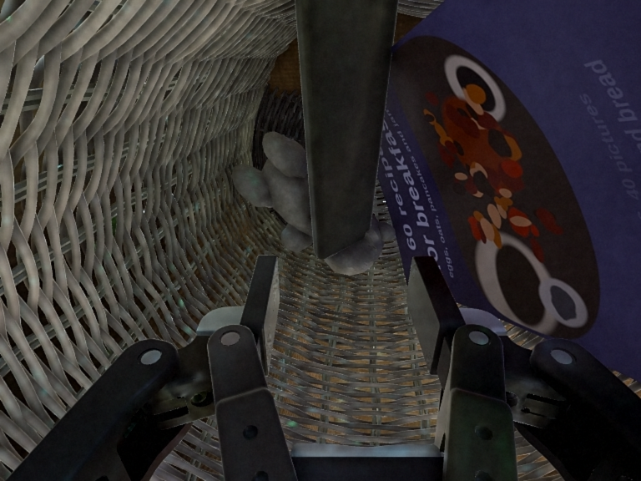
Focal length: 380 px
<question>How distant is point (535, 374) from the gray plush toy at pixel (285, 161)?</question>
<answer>About 183 mm.</answer>
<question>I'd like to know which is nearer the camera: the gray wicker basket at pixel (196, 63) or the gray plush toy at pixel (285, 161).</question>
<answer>The closer one is the gray wicker basket.</answer>
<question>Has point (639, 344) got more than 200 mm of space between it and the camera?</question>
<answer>no</answer>
